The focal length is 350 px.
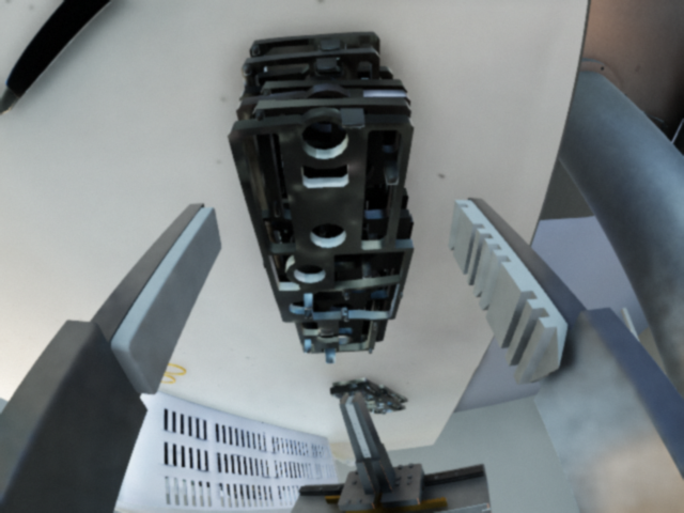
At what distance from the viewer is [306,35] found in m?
0.079

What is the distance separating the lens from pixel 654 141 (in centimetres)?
28.9

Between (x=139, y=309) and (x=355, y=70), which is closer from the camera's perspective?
(x=139, y=309)

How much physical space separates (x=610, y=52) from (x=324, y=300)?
593 millimetres

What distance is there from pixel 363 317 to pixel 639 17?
2.028ft

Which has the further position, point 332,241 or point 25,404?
point 332,241

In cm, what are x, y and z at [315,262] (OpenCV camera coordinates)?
(-0.8, 0.2, 10.4)

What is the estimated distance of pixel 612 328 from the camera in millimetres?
34

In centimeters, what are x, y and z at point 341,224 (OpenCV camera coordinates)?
(0.0, -0.8, 9.2)

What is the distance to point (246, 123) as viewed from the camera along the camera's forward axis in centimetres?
6.8

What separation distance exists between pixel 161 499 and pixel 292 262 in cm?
32.6

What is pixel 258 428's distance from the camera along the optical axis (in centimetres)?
45.0

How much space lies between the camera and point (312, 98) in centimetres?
7.0

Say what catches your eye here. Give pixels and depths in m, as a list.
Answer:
- white plastic basket (142, 490): 0.247 m
- black craft knife (62, 22): 0.058 m

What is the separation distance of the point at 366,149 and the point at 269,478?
0.484 metres

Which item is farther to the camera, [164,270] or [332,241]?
[332,241]

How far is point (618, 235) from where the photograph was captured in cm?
32.8

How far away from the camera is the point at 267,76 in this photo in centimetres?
8.1
